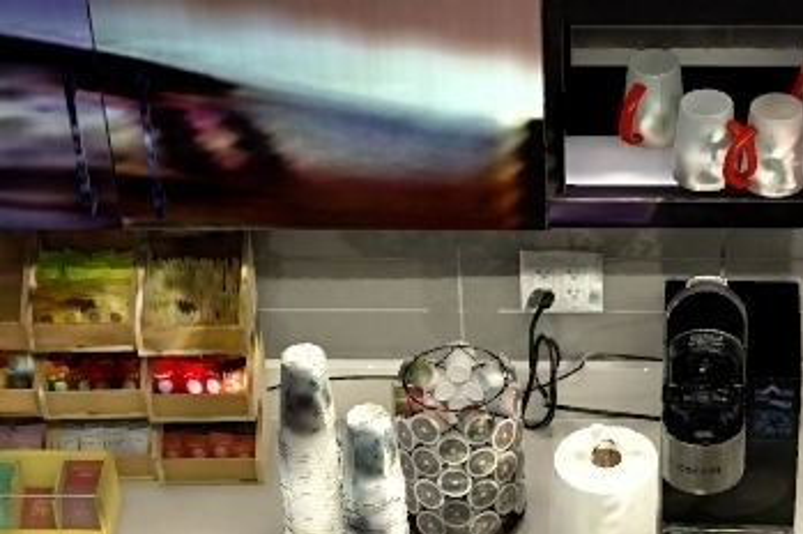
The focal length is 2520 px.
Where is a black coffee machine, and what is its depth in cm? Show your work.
Pixel: (748, 417)
Edges: (727, 522), (734, 281)
Size in pixels = sqrt((734 - 727)^2 + (522 - 281)^2) = 241 px
Actual size ≈ 36.2 cm
Depth = focal length * actual size / size in pixels = 2520 * 36.2 / 241 = 378.5 cm
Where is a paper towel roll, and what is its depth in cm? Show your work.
Pixel: (608, 500)
Edges: (556, 529), (655, 529)
Size in pixels = 655 - 556 = 99 px
Actual size ≈ 13.8 cm
Depth = focal length * actual size / size in pixels = 2520 * 13.8 / 99 = 351.3 cm
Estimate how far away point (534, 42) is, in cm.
322.5
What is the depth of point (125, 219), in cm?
341.8
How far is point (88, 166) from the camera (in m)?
3.363
